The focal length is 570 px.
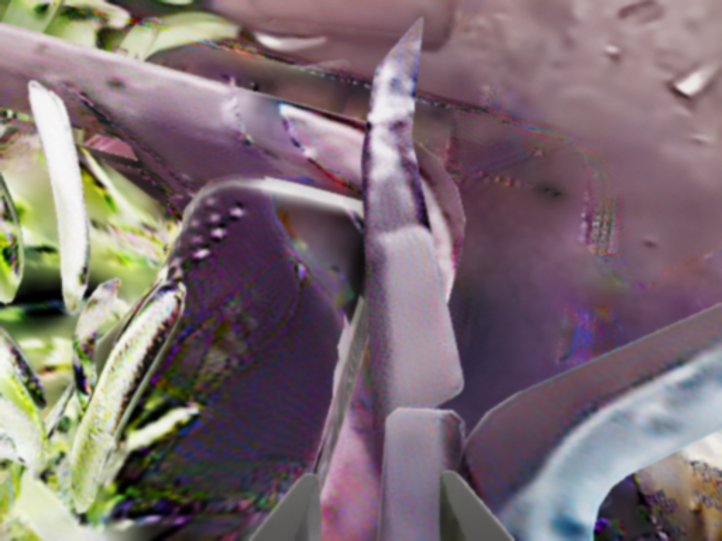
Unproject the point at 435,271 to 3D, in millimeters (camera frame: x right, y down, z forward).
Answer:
(21, 0, 162)

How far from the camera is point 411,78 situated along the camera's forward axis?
18.0 cm

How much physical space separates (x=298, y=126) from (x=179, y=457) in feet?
0.349

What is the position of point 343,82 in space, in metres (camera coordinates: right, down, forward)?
(-0.016, -0.171, 0.520)

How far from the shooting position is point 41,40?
0.625 feet

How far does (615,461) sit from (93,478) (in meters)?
0.128

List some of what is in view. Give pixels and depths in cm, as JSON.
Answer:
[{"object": "knife", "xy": [401, 395], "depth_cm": 15.2}]

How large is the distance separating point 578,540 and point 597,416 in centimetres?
2.9

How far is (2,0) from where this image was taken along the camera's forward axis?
46.2 cm

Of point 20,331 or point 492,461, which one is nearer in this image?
point 492,461

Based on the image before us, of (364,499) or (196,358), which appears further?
(196,358)

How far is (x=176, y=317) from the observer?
0.129 meters

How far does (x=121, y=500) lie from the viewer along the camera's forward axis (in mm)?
155

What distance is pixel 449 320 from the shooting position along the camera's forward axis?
0.158 meters

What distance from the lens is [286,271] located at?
6.82 inches

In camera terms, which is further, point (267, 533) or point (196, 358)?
point (196, 358)

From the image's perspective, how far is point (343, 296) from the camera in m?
0.171

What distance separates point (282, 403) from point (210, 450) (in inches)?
0.99
